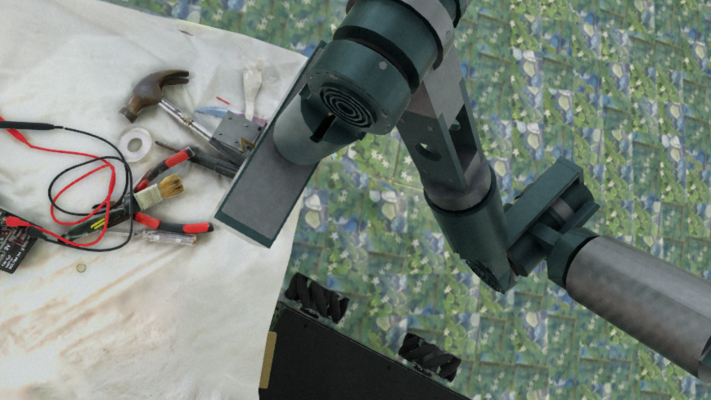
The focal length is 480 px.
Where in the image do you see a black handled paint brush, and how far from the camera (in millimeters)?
[171,183], 666 millimeters

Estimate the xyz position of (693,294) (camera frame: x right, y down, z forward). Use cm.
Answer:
(23.8, 6.7, 34.8)

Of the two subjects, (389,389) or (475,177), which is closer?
(475,177)

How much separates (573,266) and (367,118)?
0.290 metres

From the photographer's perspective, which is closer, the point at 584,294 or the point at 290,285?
the point at 584,294

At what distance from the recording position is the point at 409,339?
4.337 feet

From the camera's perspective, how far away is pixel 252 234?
0.327 metres

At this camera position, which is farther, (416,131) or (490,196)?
(490,196)

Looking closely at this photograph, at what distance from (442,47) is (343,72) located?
0.050 m

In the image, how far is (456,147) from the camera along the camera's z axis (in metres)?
0.323

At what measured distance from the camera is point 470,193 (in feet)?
1.064

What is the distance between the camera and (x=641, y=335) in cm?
37.3

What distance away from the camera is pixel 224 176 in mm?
700

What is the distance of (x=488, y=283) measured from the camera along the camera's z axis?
1.668 ft

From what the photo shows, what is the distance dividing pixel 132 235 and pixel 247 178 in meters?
0.411

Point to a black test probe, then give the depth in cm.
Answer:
(20, 126), 62.1 cm

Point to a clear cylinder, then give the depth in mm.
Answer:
[191, 240], 678 mm

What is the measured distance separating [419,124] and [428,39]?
0.068 m

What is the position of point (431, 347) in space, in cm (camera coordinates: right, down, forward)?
(19.5, 37.8, 124.7)

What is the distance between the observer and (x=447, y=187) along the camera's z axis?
0.333 metres
